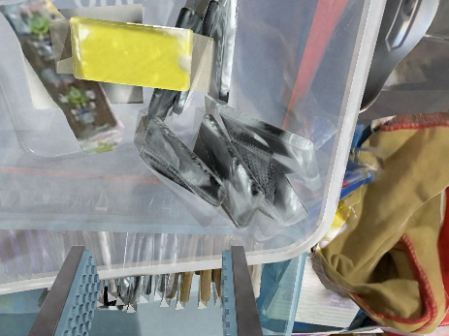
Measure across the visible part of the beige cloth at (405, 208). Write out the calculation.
True size: about 20.1 cm
Endpoints: (366, 313), (441, 112)
Apparent size = sqrt((441 - 366)^2 + (313 - 112)^2) = 215 px
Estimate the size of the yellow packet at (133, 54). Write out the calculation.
True size: about 9.2 cm
Endpoints: (52, 45), (212, 63)
Apparent size = sqrt((212 - 52)^2 + (63 - 45)^2) = 161 px
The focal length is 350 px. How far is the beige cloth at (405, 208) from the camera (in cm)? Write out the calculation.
Depth = focal length * true size / apparent size = 350 * 20.1 / 215 = 32.7 cm
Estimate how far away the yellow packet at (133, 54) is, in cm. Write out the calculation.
Depth = focal length * true size / apparent size = 350 * 9.2 / 161 = 20.0 cm
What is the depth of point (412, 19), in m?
0.26
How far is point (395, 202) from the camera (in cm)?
30.8
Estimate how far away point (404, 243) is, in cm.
33.2
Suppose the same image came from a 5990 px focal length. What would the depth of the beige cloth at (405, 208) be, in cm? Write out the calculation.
Depth = focal length * true size / apparent size = 5990 * 20.1 / 215 = 560.0 cm
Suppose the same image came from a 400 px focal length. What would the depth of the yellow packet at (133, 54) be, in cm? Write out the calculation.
Depth = focal length * true size / apparent size = 400 * 9.2 / 161 = 22.9 cm
